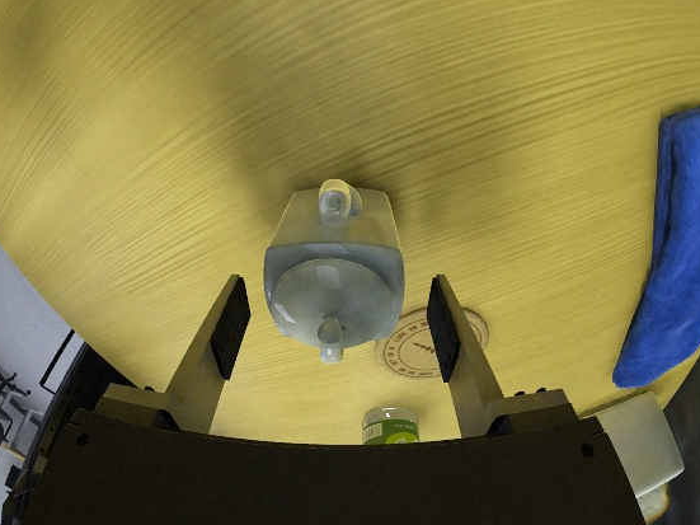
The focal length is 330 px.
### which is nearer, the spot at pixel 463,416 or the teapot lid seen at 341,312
The spot at pixel 463,416.

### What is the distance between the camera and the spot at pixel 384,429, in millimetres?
313mm.

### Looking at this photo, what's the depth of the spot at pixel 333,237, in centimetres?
13.8cm.

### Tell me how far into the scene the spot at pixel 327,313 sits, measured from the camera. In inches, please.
5.6in.

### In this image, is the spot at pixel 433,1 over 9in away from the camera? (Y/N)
N.

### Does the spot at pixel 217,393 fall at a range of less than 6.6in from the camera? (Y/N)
Y.

